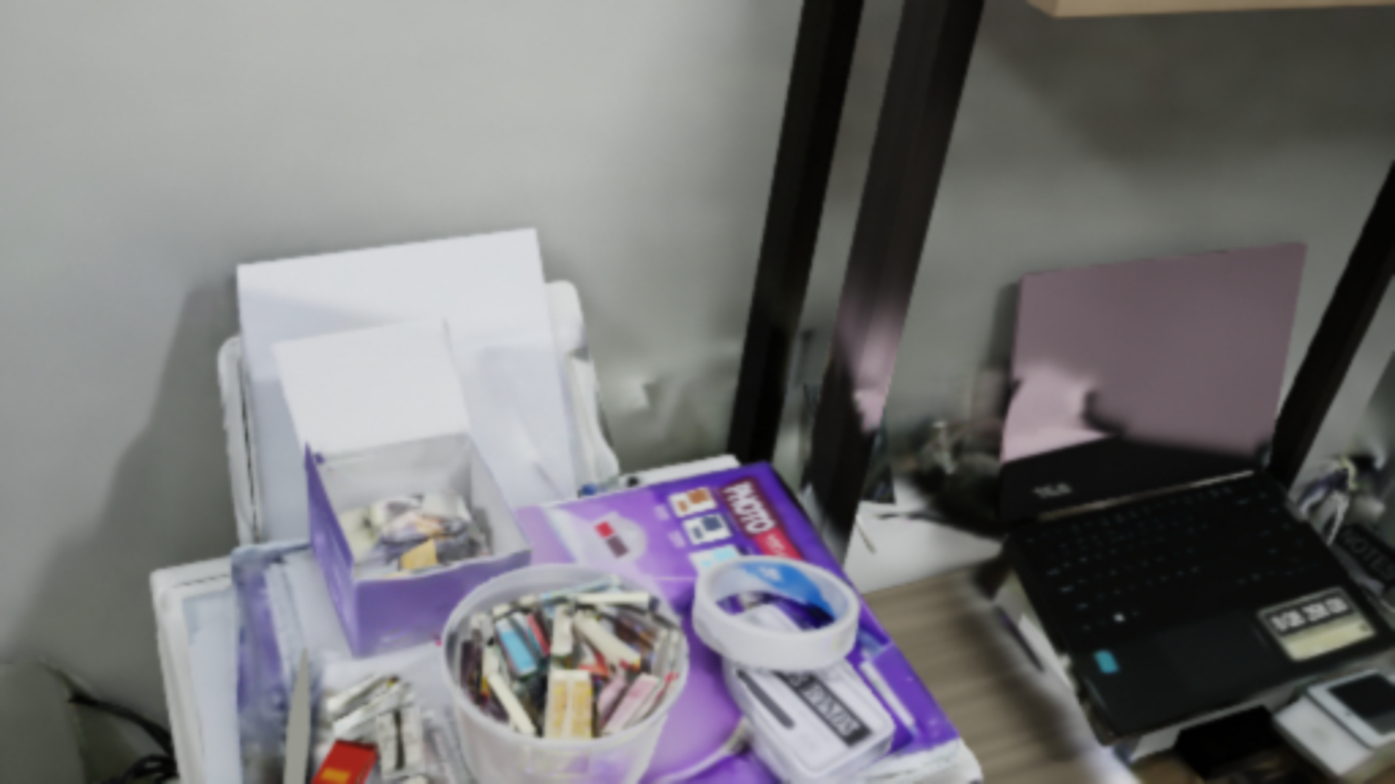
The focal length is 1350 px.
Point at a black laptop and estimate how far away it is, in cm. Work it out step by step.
Position in the image: (1118, 415)
Edges: (1123, 261), (1225, 710)
Size in pixels = √((1225 − 1123)² + (710 − 261)²) = 460 px
True size ≈ 39.4 cm
Depth = focal length × true size ÷ size in pixels = 1350 × 39.4 ÷ 460 = 115.6 cm
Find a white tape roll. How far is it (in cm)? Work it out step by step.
Position in the image: (826, 594)
Edges: (694, 599), (858, 626)
Size in pixels = √((858 − 694)² + (626 − 599)²) = 166 px
True size ≈ 8.6 cm
Depth = focal length × true size ÷ size in pixels = 1350 × 8.6 ÷ 166 = 69.9 cm
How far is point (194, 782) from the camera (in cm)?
68.9
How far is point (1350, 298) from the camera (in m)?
1.38
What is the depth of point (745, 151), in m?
0.98
